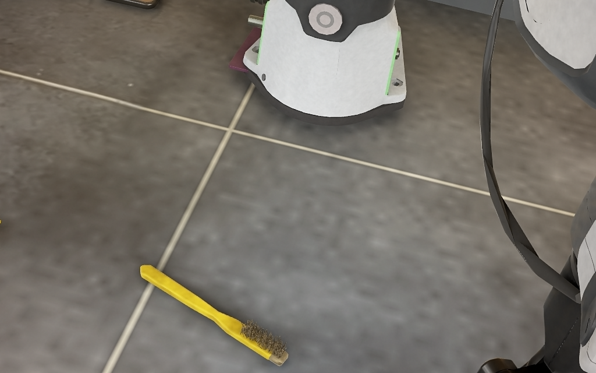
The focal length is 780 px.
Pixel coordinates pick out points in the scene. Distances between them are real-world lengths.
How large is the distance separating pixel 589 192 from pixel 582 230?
0.018 meters

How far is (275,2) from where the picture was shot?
81.8 cm

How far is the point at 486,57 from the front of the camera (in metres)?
0.494

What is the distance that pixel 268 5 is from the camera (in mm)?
826

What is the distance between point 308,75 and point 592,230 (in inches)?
19.64

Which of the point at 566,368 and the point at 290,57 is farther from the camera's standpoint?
the point at 290,57

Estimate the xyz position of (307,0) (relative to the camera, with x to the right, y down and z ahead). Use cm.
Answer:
(0.9, -18.1, 76.2)

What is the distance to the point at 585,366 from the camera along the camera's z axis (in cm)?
31.7

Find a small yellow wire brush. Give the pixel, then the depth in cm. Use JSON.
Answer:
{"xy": [266, 344], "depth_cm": 63.1}

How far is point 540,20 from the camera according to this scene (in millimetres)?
355

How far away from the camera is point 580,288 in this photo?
0.352m

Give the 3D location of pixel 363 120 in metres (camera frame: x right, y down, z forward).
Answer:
(0.071, -0.072, 0.852)

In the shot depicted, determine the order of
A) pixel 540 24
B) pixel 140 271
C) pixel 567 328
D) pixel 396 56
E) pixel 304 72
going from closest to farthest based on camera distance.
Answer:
1. pixel 540 24
2. pixel 567 328
3. pixel 140 271
4. pixel 304 72
5. pixel 396 56

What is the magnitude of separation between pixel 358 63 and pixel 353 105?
0.155ft

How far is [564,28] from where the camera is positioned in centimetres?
33.8

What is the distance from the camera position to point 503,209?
1.467ft

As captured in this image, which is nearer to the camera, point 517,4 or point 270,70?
point 517,4

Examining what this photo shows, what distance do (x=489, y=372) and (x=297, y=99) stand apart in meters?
0.475
